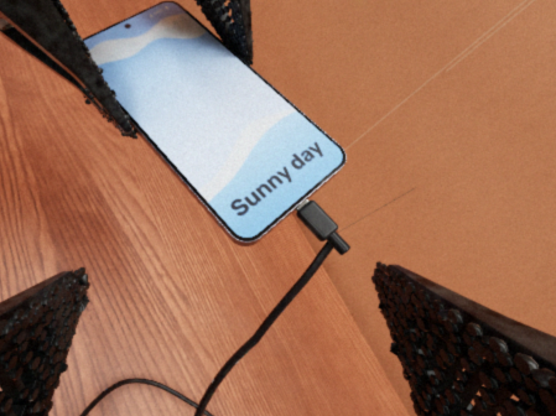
[request] Please tell me the depth of the black charging cable at (x=295, y=292) as seen from the camera.
A. 5.0 cm
B. 7.2 cm
C. 10.2 cm
D. 14.6 cm
[reply] D
[request] Looking at this photo, what's the depth of the surface at (x=88, y=312)?
A. 13.2 cm
B. 58.2 cm
C. 27.8 cm
D. 6.3 cm
[reply] C
[request] distance the small usb plug at (x=326, y=228) and the black charging cable at (x=295, y=292)
A. 1.8 cm
B. 3.5 cm
[reply] B
[request] The surface at (x=322, y=381) and the small usb plug at (x=326, y=228): which one is nearer to the camera?
A. the surface at (x=322, y=381)
B. the small usb plug at (x=326, y=228)
[reply] B
[request] For this image, determine the depth of the phone at (x=202, y=143).
A. 7.1 cm
B. 10.2 cm
C. 14.5 cm
[reply] C
[request] Could you figure out which of the surface at (x=97, y=150) and the surface at (x=182, y=157) is farther away?
A. the surface at (x=97, y=150)
B. the surface at (x=182, y=157)
[reply] A
[request] How far back from the lens is the surface at (x=456, y=103)?
A. 12.4 cm
B. 21.3 cm
C. 7.3 cm
D. 36.3 cm
[reply] D
